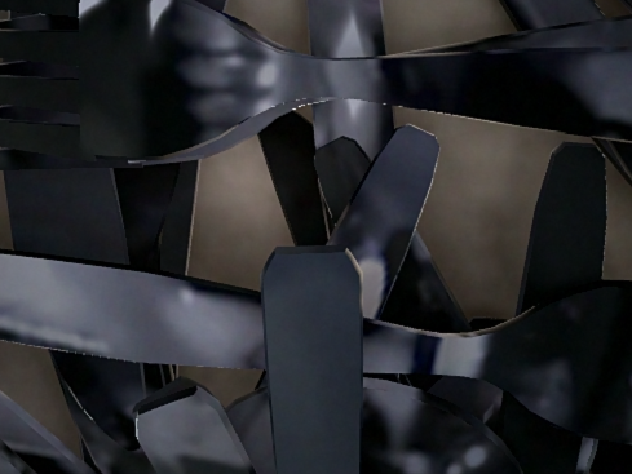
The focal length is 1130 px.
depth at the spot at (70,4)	161 millimetres
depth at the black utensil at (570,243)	174 millimetres
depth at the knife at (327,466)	163 millimetres
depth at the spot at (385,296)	188 millimetres
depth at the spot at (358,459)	163 millimetres
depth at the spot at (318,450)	162 millimetres
